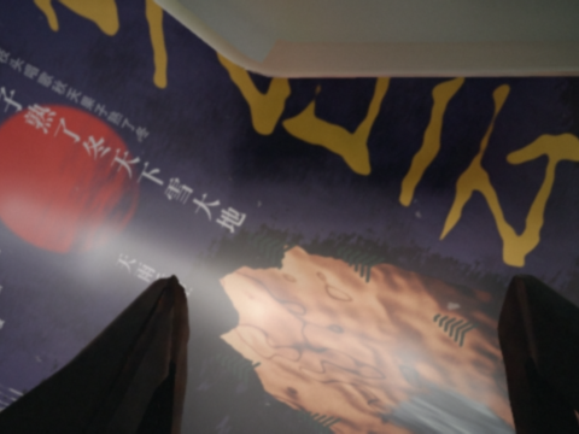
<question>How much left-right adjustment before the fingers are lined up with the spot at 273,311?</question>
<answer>Left by 1.3 centimeters</answer>
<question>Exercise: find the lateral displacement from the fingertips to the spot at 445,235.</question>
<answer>Right by 2.4 centimeters</answer>
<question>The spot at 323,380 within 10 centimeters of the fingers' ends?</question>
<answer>Yes</answer>
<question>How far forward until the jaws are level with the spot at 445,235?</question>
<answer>~3.0 centimeters</answer>
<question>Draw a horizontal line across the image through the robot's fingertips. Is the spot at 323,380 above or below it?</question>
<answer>Below</answer>
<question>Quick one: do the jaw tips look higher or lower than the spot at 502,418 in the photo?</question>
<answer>Higher</answer>
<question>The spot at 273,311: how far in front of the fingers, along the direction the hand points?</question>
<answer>~2.5 centimeters</answer>
